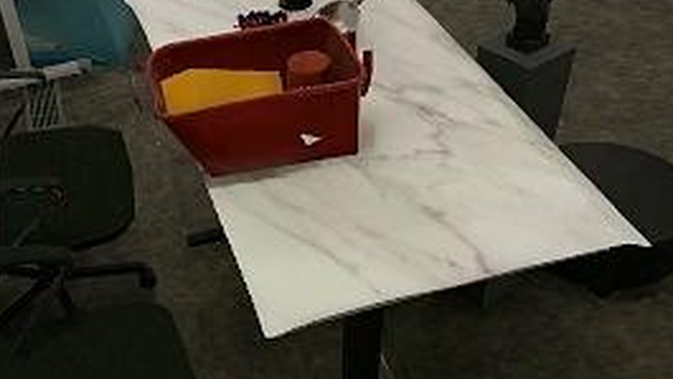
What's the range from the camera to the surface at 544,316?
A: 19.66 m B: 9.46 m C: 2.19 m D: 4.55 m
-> C
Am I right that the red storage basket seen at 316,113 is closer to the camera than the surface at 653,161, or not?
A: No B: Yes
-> B
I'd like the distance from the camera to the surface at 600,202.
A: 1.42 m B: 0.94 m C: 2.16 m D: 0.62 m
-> A
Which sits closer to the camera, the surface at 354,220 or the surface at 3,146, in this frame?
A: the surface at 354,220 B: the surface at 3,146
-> A
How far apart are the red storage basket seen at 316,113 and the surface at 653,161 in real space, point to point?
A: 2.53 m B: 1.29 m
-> B
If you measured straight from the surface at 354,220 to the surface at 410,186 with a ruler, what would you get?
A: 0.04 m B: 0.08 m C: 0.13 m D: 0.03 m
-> C
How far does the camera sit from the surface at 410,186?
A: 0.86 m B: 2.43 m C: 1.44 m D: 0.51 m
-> C
